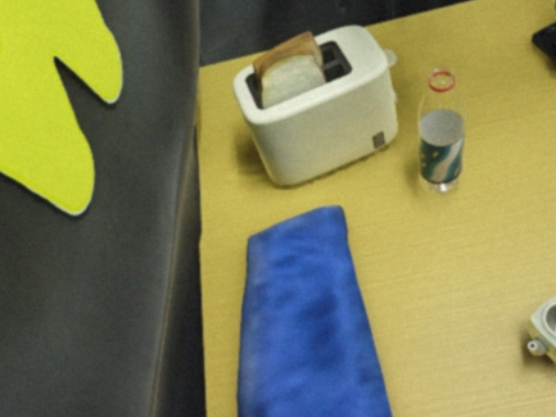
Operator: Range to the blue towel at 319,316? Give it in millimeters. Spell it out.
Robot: Seven hundred ninety-four millimetres
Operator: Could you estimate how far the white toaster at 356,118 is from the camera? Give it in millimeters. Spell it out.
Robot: Eight hundred seventy-one millimetres
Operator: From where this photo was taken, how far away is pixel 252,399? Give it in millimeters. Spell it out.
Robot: Seven hundred sixty-five millimetres
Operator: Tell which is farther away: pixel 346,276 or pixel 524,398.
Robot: Pixel 346,276
